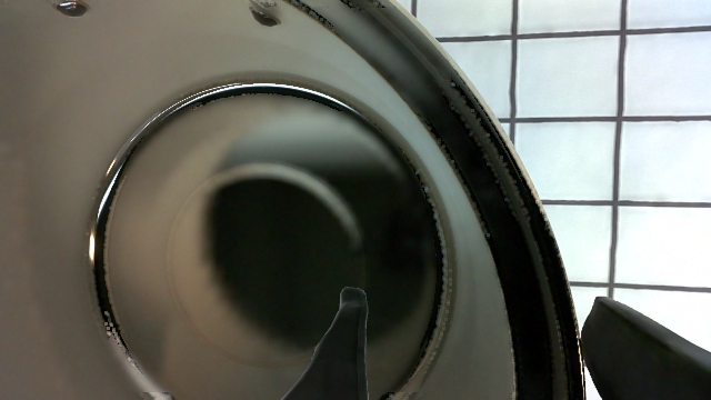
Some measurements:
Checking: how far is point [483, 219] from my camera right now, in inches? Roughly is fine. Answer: about 3 inches
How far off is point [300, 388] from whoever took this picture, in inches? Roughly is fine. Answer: about 3 inches
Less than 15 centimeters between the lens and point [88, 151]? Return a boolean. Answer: false
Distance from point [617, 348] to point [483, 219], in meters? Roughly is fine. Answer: about 0.06 meters
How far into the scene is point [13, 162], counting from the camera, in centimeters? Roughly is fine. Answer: about 17 centimeters
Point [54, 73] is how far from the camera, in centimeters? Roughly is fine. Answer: about 15 centimeters
